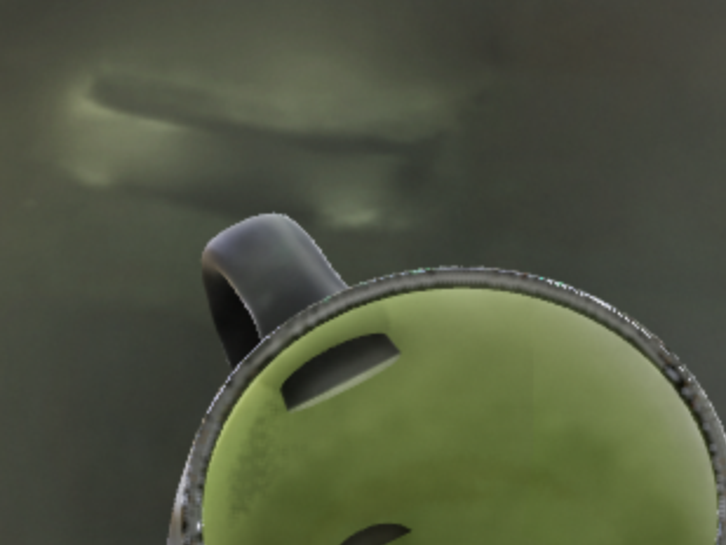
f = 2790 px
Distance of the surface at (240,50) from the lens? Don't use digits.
Six hundred twenty-nine millimetres.
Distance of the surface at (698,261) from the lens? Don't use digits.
Five hundred ninety-four millimetres.
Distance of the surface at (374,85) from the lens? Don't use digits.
Six hundred twenty-two millimetres.
